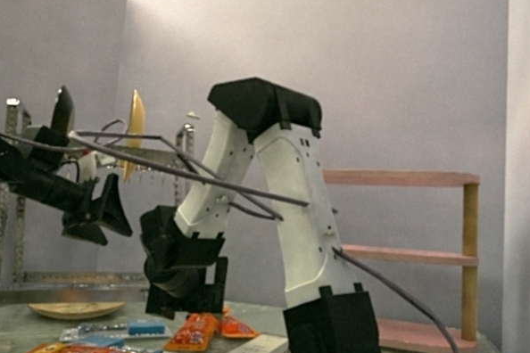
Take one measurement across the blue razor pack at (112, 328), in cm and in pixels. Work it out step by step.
True size ≈ 19.8 cm
Opposite edges: (62, 331), (166, 326)
Size in the image = √((166 - 62)² + (331 - 326)²) = 104 px
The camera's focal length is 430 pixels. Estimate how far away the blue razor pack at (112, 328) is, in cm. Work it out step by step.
Distance = focal length · true size / size in the image = 430 · 19.8 / 104 = 81.9 cm
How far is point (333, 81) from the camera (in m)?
1.278
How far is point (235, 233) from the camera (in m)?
1.296
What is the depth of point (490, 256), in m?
1.105
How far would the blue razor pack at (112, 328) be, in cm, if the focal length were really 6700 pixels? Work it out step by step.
Distance = focal length · true size / size in the image = 6700 · 19.8 / 104 = 1275.6 cm
